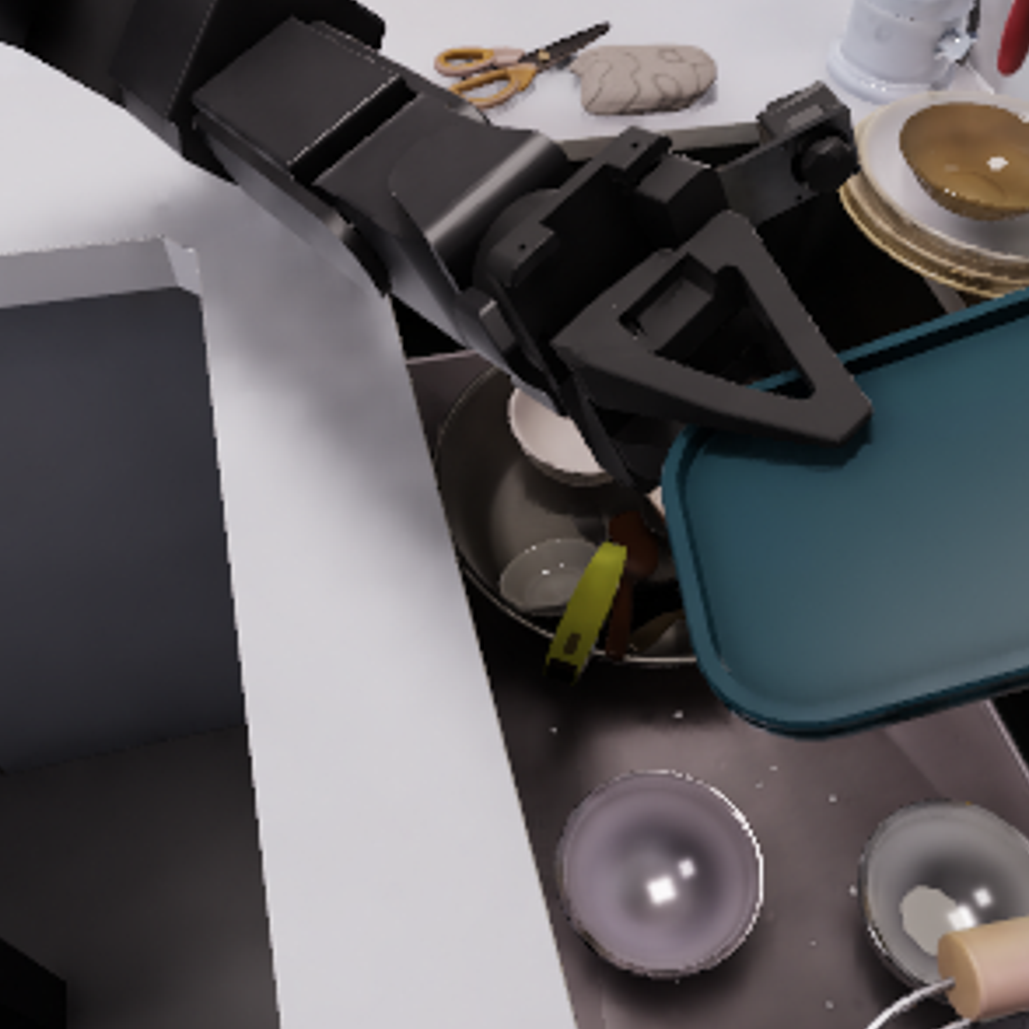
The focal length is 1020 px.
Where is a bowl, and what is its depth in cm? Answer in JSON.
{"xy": [642, 831], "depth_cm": 62.9}
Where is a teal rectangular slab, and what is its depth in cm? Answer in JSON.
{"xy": [999, 498], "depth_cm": 24.7}
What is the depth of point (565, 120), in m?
0.762
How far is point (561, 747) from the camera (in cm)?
67.7
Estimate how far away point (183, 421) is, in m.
0.814
